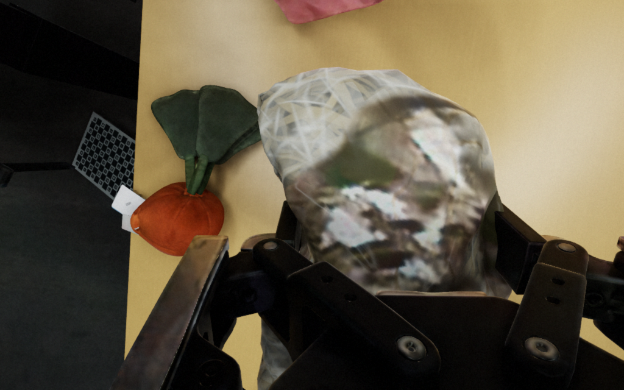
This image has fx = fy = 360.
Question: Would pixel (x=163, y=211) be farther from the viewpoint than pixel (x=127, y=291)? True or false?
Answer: false

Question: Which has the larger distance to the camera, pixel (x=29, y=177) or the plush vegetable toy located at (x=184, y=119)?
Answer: pixel (x=29, y=177)

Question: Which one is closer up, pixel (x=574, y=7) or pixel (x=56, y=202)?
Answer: pixel (x=574, y=7)

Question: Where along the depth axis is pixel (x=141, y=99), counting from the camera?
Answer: roughly 401 millimetres

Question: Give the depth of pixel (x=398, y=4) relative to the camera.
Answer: roughly 389 millimetres

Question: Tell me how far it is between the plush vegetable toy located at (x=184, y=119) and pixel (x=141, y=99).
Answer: roughly 60 millimetres

